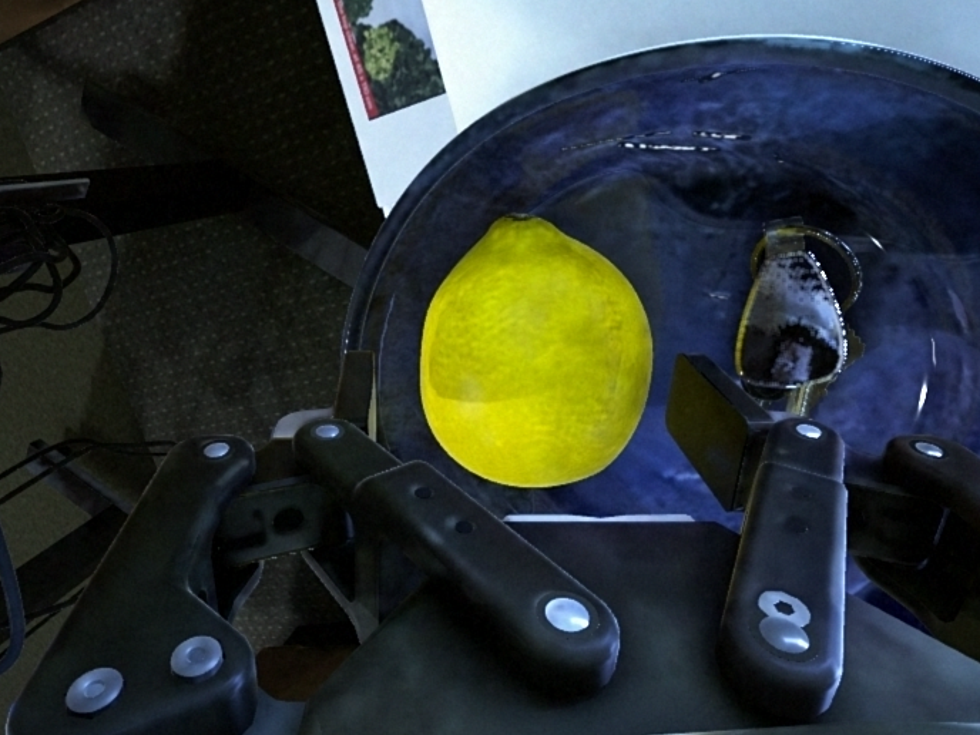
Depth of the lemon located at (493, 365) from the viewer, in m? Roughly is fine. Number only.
0.16
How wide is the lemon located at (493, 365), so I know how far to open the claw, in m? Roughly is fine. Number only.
0.06
